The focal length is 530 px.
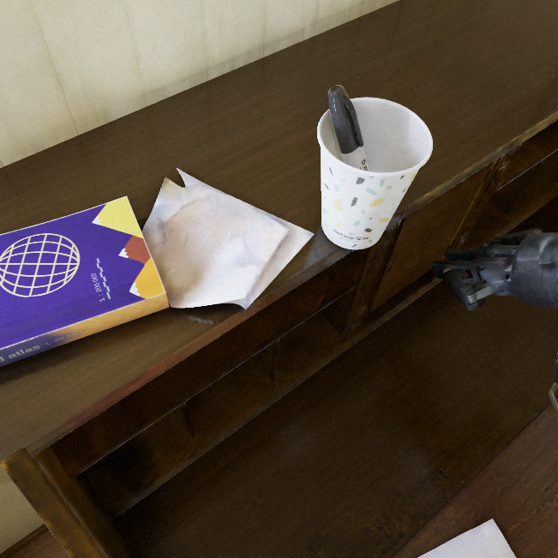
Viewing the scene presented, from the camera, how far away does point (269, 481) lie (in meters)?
0.620

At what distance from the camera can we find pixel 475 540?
0.592 meters

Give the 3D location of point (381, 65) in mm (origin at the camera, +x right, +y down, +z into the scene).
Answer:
(123, -257, 646)

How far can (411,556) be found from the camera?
0.583 metres

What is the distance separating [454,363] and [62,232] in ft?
1.703

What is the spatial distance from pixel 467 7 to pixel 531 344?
47.0 cm

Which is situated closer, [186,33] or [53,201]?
[53,201]

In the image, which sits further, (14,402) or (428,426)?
(428,426)

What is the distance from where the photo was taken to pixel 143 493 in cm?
60.3

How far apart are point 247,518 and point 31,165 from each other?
0.438 metres

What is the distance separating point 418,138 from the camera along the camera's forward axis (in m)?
0.433

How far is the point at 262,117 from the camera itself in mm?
584

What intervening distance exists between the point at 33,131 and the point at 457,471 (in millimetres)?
608

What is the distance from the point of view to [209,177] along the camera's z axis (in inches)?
20.99

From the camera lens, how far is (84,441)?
504 millimetres

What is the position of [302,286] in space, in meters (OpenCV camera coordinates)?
(0.027, 0.009, 0.610)

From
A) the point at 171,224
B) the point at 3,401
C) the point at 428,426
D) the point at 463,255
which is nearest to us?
the point at 3,401
